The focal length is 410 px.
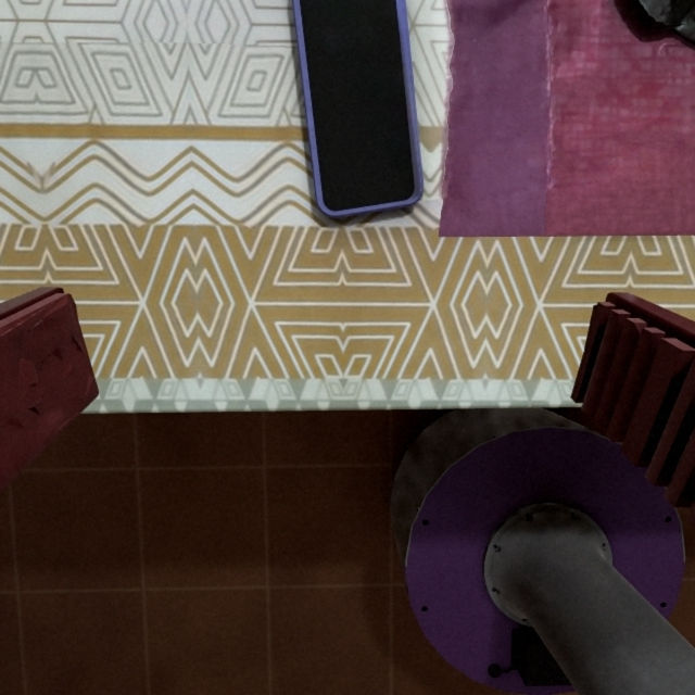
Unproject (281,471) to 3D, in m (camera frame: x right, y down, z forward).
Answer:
(-0.177, 0.335, 1.103)

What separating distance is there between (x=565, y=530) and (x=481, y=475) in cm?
17.4

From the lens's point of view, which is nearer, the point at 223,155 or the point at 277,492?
the point at 223,155

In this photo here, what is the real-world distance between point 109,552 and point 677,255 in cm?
135.6

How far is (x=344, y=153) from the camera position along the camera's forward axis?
28.8 cm

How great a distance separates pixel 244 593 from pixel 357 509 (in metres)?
0.390

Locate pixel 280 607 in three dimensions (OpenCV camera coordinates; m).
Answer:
(-0.185, 0.719, 1.133)

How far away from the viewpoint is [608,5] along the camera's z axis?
0.292 m

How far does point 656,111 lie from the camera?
0.298 meters

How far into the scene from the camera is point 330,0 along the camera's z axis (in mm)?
280

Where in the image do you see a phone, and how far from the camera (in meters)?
(359, 117), 0.286 meters

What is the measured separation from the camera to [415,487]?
34.30 inches

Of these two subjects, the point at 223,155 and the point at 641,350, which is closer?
the point at 641,350

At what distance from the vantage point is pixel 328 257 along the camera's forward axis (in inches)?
11.93

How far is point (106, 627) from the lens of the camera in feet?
3.705

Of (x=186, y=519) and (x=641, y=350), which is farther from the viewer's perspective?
(x=186, y=519)

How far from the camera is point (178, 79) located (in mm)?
292

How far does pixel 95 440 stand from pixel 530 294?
1.160 meters
